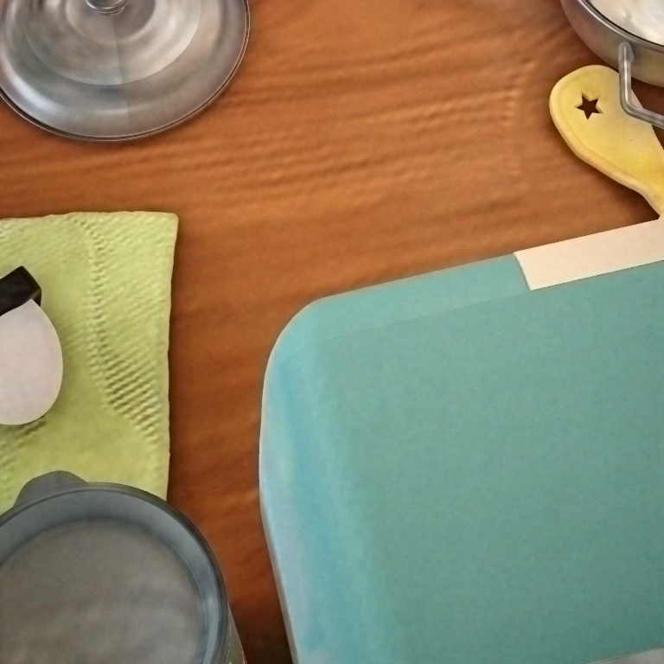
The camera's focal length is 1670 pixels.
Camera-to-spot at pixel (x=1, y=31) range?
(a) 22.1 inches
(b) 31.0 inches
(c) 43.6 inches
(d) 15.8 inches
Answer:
a
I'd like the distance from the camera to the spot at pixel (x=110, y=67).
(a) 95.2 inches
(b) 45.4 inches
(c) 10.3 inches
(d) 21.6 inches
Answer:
d
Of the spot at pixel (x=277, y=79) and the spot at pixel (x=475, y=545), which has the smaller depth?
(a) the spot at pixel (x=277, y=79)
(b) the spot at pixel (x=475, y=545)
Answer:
b
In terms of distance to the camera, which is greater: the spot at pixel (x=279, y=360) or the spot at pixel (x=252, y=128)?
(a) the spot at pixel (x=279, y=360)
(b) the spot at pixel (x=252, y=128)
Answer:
b
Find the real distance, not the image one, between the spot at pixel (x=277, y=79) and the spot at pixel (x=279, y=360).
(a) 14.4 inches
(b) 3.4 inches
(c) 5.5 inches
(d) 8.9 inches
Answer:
d
